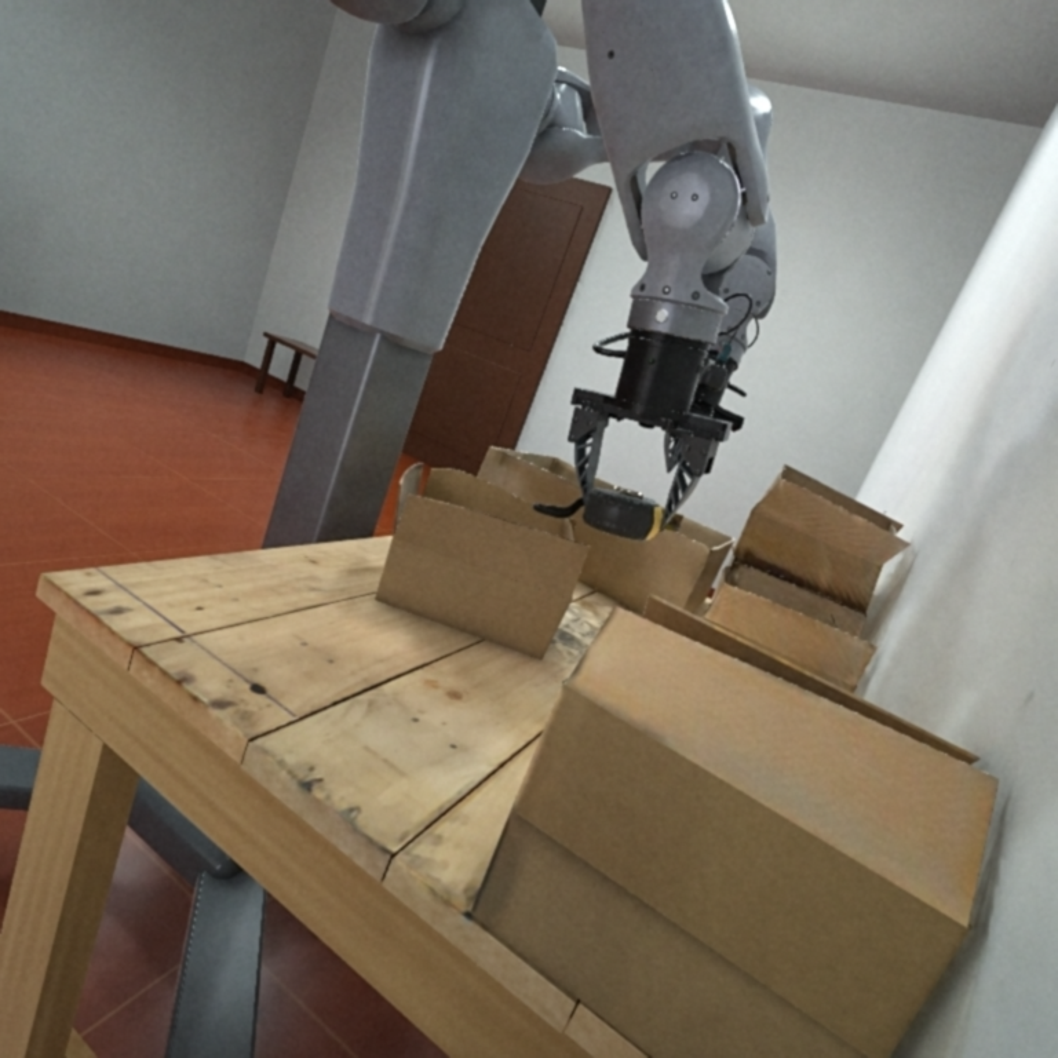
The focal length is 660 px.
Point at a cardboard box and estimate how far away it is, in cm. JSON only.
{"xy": [827, 898], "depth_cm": 25.3}
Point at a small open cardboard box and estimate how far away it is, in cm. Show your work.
Location: (438, 564)
Edges: (394, 527), (572, 591)
Apparent size = √((572 - 394)² + (591 - 527)²) = 189 px
Physical size ≈ 17.7 cm
Distance = focal length × physical size / apparent size = 660 × 17.7 / 189 = 61.8 cm
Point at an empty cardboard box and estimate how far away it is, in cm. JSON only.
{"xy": [809, 542], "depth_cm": 81.3}
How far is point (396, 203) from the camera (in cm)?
76.4
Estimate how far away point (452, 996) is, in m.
0.341
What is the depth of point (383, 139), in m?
0.752
